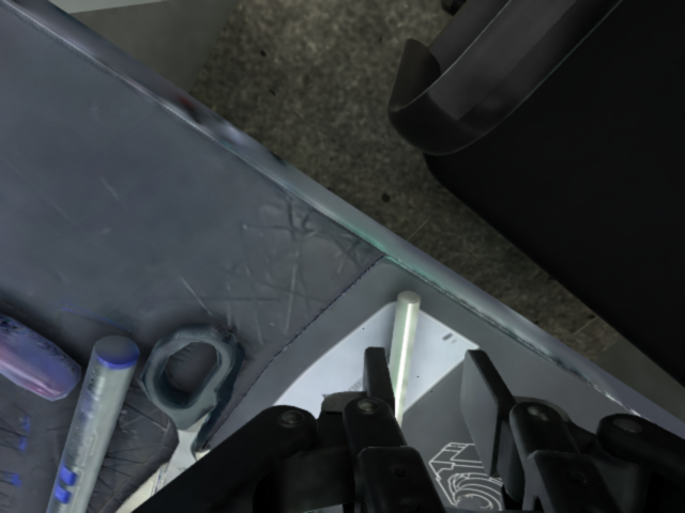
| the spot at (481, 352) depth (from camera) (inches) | 6 |
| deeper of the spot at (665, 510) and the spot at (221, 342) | spot at (221, 342) |
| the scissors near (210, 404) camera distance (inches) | 8 |
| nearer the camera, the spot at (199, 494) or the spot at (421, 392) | spot at (199, 494) |
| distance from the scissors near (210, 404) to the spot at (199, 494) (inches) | 4 |
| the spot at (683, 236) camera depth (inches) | 19 |
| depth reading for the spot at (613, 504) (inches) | 3 |
